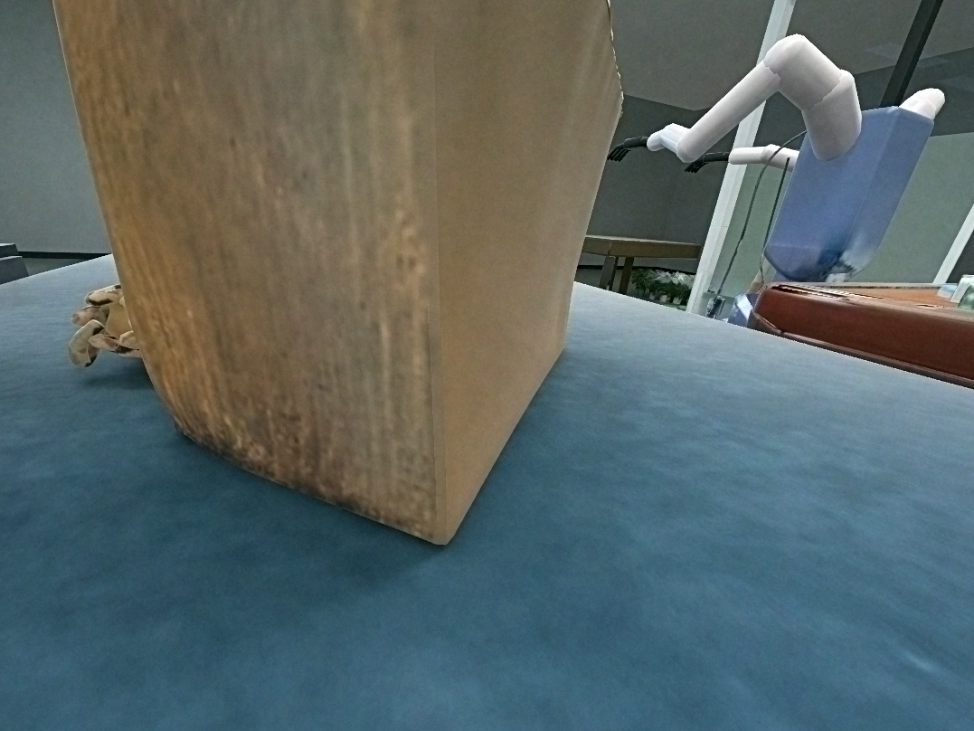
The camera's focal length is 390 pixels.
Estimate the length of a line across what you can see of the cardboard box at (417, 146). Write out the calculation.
Real span ≈ 20.8 cm
Opposite edges: (105, 225), (622, 95)
Span in the image = √((622 - 105)² + (225 - 95)²) = 533 px
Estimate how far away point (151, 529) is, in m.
0.114
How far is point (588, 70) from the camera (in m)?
0.135
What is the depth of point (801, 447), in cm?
18.4
